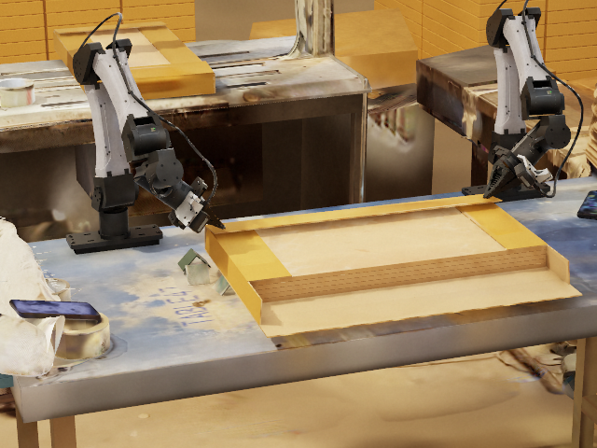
The distance from the camera to the brown rectangular slab at (333,287) comes out to 2.93 m.
The distance from the camera to the tape roll at (14,89) comes out to 3.83 m.
The distance from the camera to pixel (281,259) comes out to 2.98 m.
The distance from the camera to pixel (361,90) comes out to 4.07 m.
The distance from the camera to the green block at (196,277) comes out to 3.08 m.
The distance from the camera to pixel (254,197) comes out to 4.20 m.
Going straight from pixel (495,135) to the brown rectangular slab at (333,287) covers 0.75 m.
